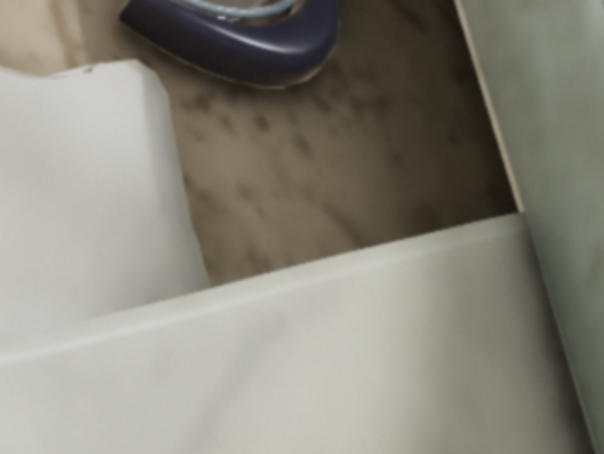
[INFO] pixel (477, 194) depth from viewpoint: 48.1 cm.
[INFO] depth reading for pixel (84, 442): 33.0 cm.
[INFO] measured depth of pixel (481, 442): 39.3 cm.
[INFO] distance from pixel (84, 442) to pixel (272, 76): 13.5 cm.
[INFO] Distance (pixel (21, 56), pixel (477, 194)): 9.5 cm.
